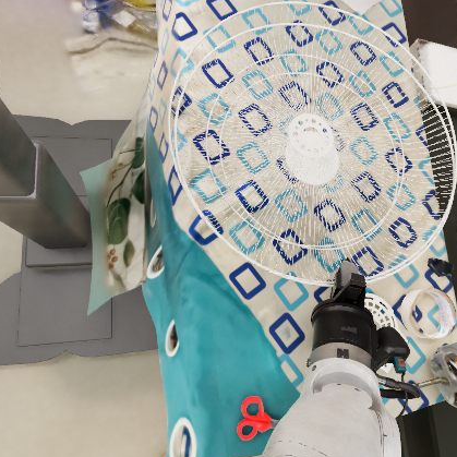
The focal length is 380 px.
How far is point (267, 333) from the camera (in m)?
0.582
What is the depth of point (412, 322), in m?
0.616
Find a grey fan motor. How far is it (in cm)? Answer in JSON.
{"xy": [454, 369], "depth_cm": 56.9}
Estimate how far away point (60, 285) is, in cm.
116.9
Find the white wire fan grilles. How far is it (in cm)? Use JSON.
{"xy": [308, 146], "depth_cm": 62.9}
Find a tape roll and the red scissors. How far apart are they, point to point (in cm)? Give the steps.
Tape roll: at (436, 293), depth ~ 64.8 cm
Red scissors: at (259, 420), depth ~ 54.3 cm
Difference in the image plane ~ 34.2 cm
Depth difference = 64.8 - 54.3 = 10.5 cm
Total distance = sqrt(difference in the image plane**2 + depth difference**2) = sqrt(34.2**2 + 10.5**2) = 35.8 cm
